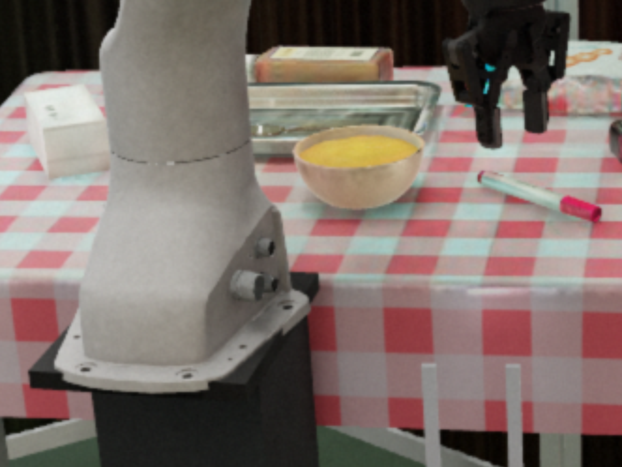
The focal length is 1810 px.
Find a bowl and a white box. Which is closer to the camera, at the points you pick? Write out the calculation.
Bowl: at (364, 180), depth ≈ 160.0 cm
White box: at (55, 115), depth ≈ 179.1 cm
Depths: 160.0 < 179.1
Closer to the camera: bowl
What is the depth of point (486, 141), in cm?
158.4
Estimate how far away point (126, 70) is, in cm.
133.0
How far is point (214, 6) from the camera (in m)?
1.289
